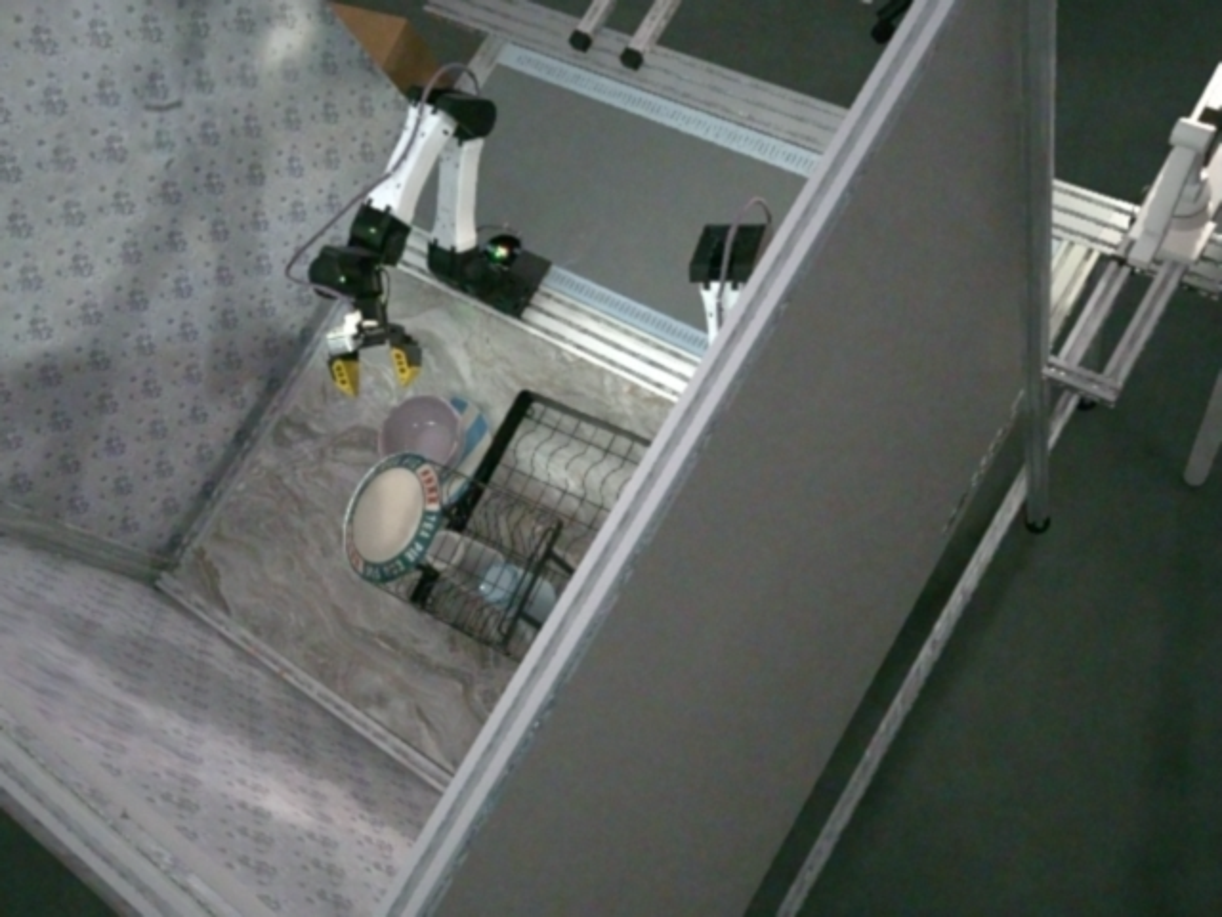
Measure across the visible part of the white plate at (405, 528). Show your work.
True span: about 19.9 cm
Edges: (362, 578), (423, 456)
Span in the image = sqrt((423 - 362)^2 + (578 - 456)^2) = 136 px
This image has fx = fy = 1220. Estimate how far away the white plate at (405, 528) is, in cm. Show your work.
Depth = focal length * true span / span in the image = 1220 * 19.9 / 136 = 178.5 cm
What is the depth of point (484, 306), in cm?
221.3
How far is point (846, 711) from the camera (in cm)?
180.8
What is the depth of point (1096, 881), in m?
2.30
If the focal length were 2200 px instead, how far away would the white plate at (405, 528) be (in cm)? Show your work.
Depth = focal length * true span / span in the image = 2200 * 19.9 / 136 = 321.9 cm
